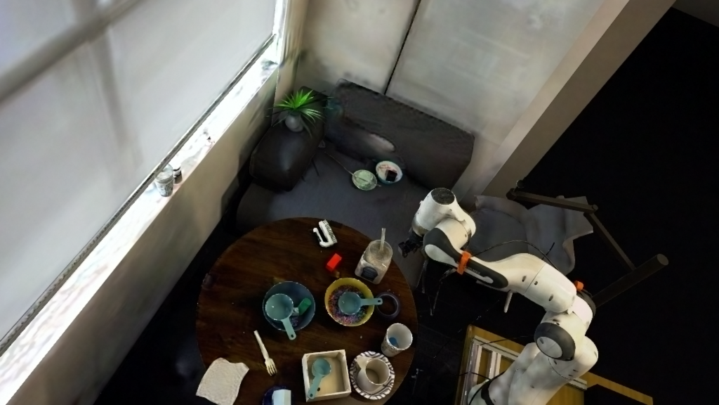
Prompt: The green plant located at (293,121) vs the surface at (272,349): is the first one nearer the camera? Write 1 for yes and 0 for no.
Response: 0

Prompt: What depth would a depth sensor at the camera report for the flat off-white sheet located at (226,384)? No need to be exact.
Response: 1.4 m

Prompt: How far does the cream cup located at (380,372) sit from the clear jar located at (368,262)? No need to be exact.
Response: 0.4 m

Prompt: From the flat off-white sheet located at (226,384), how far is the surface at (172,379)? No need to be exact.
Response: 1.2 m

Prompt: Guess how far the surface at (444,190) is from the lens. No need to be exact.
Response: 1.4 m

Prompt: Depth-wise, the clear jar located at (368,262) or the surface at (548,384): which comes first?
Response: the surface at (548,384)

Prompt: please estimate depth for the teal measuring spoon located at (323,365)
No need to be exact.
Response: 1.5 m

